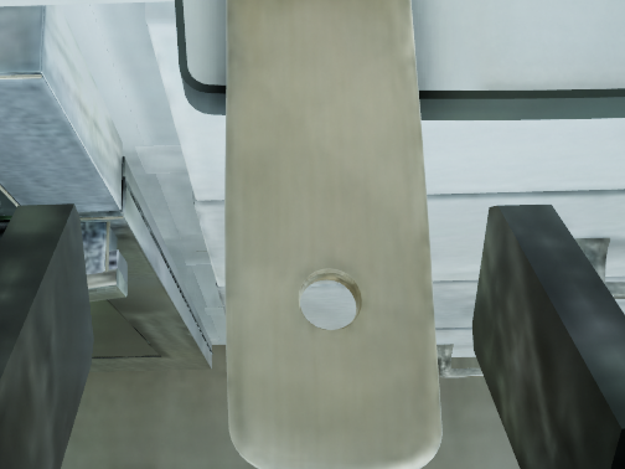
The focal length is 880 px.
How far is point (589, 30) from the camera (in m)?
0.131
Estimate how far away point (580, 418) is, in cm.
7.5
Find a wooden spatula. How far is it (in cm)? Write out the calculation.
Pixel: (349, 196)
Opposite edges: (224, 223), (429, 217)
Size in pixels = √((429 − 224)² + (223 − 217)²) = 205 px
True size ≈ 2.7 cm
Distance = focal length × true size ÷ size in pixels = 880 × 2.7 ÷ 205 = 11.6 cm
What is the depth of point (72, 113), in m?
0.272
